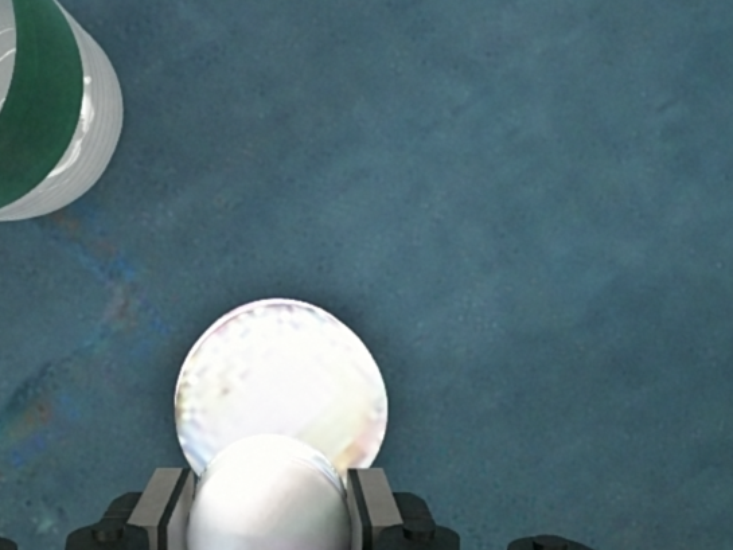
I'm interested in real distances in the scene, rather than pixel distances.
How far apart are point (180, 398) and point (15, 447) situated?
0.068 m

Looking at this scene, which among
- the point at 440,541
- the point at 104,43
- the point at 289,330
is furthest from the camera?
the point at 104,43

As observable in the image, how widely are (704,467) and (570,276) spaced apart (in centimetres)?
7.5

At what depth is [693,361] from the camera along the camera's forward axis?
0.319m

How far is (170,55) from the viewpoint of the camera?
0.297m

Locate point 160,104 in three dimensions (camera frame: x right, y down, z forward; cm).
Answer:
(-6.3, -5.2, 29.8)

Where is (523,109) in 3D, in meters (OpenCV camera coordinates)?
(0.048, -0.051, 0.308)

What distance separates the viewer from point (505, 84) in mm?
307

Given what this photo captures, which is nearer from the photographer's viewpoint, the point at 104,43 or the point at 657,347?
the point at 104,43

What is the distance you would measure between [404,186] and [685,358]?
104mm

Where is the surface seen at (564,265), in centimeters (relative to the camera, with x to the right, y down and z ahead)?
(6.1, -0.3, 31.3)

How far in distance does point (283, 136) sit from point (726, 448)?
17.1cm

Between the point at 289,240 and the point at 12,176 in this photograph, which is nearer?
the point at 12,176

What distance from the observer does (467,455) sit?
31.5 centimetres

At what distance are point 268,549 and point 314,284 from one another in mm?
139

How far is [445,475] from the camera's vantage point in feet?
1.033

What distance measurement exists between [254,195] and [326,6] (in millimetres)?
62

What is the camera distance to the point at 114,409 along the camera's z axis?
30.4 cm

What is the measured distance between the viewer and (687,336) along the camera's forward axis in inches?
12.52

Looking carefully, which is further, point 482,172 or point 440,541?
point 482,172

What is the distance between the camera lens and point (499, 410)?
12.39 inches

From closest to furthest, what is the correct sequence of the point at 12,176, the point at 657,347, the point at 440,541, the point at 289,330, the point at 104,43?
the point at 440,541, the point at 12,176, the point at 289,330, the point at 104,43, the point at 657,347

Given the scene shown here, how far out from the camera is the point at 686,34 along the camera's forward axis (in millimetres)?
310
